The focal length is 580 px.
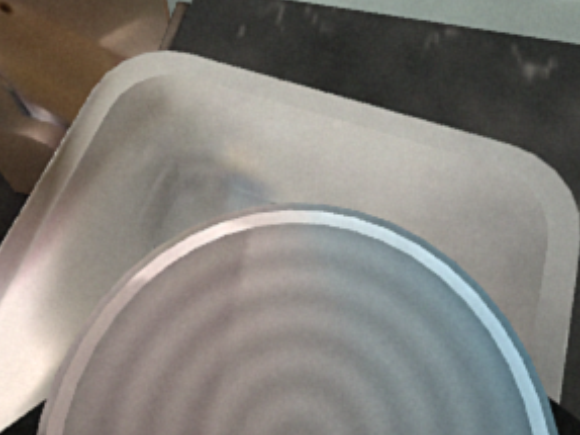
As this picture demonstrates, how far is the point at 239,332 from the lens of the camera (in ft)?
0.307

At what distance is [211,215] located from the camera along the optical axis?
0.250m

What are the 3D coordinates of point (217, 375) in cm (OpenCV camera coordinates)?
(-1.1, 2.4, 9.2)

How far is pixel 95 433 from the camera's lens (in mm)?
89

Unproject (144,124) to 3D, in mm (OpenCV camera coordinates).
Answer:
(-53, -34, 212)

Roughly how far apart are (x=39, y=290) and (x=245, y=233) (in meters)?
0.113

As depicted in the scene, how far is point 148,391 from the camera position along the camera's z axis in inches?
3.59

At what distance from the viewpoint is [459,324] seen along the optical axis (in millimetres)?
93

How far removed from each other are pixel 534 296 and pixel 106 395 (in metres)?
0.126

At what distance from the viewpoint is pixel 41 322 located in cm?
19.2

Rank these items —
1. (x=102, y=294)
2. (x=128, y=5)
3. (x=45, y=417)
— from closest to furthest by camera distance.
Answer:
(x=45, y=417), (x=102, y=294), (x=128, y=5)

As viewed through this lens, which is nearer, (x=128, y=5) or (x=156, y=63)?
(x=156, y=63)

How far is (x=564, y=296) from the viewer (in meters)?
0.167

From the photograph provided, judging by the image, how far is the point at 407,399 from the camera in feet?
0.294

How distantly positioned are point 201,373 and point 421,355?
34mm

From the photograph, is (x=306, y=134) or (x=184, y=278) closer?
(x=184, y=278)

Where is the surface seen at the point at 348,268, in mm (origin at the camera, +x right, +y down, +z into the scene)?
(10, 8, 97)

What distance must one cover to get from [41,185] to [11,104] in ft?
0.842

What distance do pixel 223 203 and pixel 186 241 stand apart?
0.156m

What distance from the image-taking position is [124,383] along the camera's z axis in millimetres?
92

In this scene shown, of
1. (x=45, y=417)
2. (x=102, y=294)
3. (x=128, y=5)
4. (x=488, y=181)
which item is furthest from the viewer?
(x=128, y=5)

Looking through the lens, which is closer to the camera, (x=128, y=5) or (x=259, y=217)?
(x=259, y=217)
